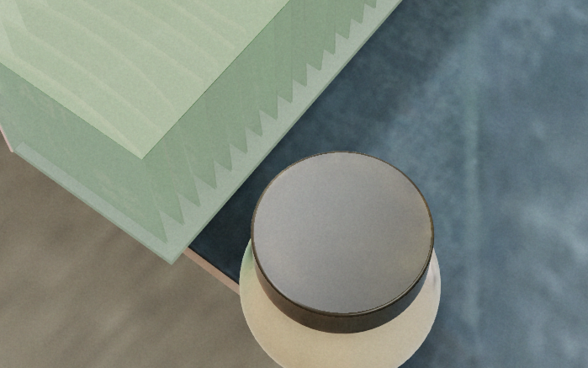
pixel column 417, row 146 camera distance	0.515 meters
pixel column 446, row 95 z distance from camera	0.528 meters
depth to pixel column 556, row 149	0.514 meters
